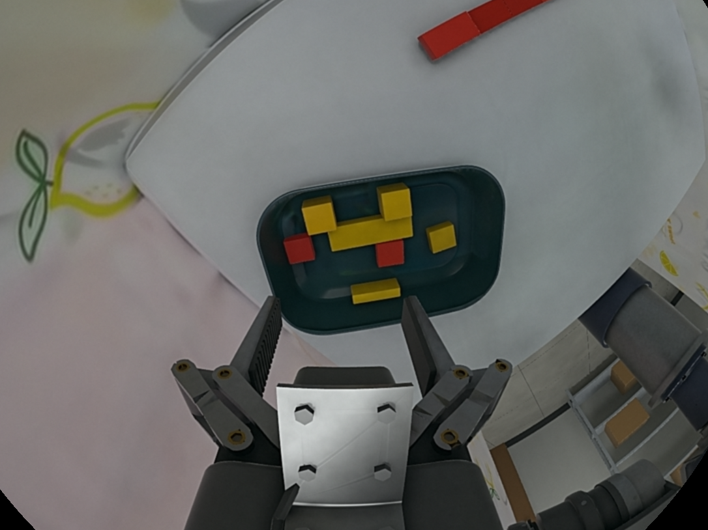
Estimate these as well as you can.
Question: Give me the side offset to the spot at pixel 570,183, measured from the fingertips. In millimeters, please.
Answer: 314 mm to the right or so.

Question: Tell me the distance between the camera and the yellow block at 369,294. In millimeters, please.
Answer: Roughly 331 mm from the viewpoint.

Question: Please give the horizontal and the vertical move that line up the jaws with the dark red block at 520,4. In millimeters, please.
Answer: You'd go 197 mm to the right and 271 mm up.

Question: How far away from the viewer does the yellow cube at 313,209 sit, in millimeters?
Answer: The depth is 283 mm.

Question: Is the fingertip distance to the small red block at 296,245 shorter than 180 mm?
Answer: Yep.

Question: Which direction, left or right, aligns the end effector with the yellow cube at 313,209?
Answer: Should be left.

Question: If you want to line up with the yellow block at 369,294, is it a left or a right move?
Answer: Hmm, right.

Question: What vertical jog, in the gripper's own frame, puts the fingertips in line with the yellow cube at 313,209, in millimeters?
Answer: Estimate: 33 mm up.

